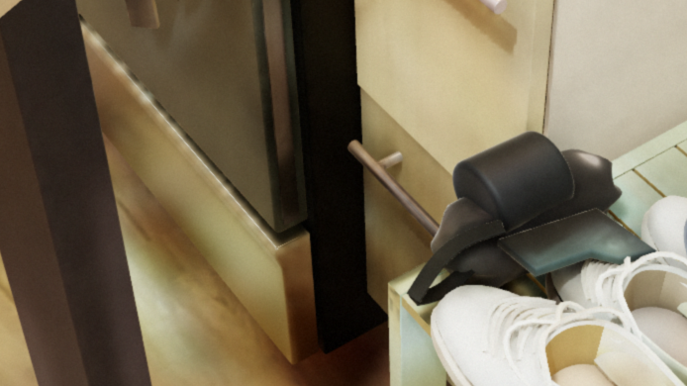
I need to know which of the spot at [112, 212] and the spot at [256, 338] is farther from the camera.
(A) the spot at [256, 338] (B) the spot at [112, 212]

A

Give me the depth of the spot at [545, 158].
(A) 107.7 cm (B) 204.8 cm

A

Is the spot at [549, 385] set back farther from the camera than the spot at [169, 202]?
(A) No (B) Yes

A

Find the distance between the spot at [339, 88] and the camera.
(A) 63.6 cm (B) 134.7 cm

B

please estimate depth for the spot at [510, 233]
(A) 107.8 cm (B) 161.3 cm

A

